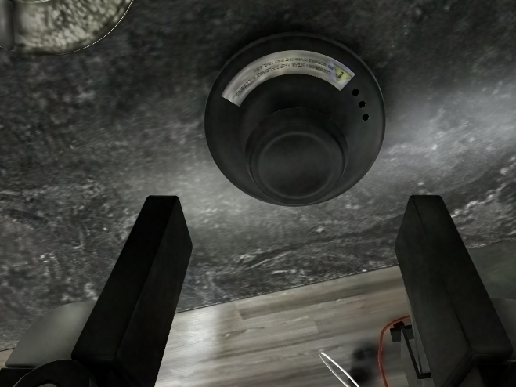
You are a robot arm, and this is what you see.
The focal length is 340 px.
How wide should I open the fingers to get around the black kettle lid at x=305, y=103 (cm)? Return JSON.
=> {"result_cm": 7.7}
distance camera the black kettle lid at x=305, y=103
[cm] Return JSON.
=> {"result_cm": 13.9}
